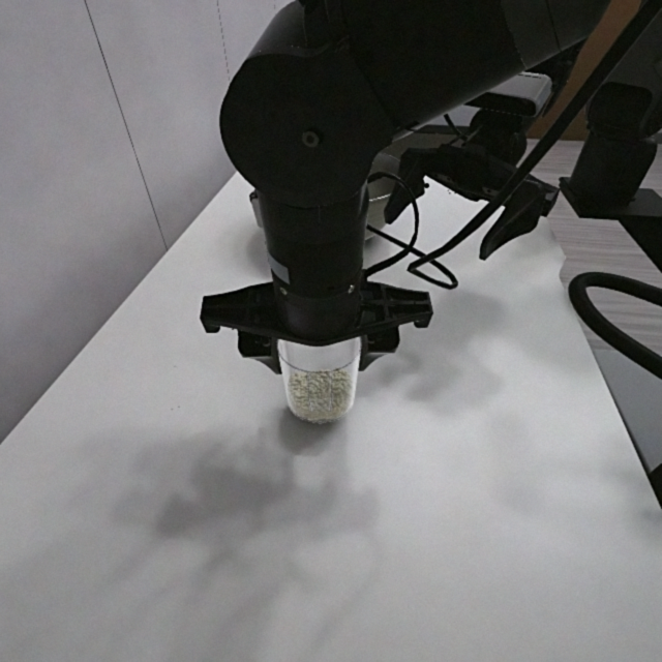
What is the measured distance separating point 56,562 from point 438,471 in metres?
0.306

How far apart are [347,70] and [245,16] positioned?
1.011 m

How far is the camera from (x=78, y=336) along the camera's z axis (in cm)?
50.1

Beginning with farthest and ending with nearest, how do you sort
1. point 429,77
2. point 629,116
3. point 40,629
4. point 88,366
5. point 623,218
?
point 623,218
point 629,116
point 88,366
point 40,629
point 429,77

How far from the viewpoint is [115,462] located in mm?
350

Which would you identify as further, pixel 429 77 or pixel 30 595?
pixel 30 595

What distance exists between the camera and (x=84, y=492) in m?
0.330

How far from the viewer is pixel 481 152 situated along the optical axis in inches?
14.86

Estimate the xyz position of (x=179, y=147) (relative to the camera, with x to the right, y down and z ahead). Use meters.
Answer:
(-0.262, -0.318, 0.682)

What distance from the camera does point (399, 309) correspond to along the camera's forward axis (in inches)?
11.23

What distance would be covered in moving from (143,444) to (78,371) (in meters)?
0.133

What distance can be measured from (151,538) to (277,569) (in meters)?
0.102

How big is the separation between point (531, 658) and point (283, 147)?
0.332m

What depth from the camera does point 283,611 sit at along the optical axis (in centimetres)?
27.0

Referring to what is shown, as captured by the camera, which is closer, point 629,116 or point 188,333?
point 188,333

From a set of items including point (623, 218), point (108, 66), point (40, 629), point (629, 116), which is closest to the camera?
point (40, 629)

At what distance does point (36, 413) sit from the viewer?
0.387 m

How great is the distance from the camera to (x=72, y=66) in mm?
447

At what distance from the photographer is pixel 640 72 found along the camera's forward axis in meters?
0.522

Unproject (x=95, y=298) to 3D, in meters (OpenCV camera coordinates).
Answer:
(-0.313, -0.043, 0.524)

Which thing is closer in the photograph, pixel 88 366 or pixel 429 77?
pixel 429 77

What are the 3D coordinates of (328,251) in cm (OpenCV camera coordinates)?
(-0.1, -4.0, 19.7)

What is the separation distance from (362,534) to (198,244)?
48.8cm
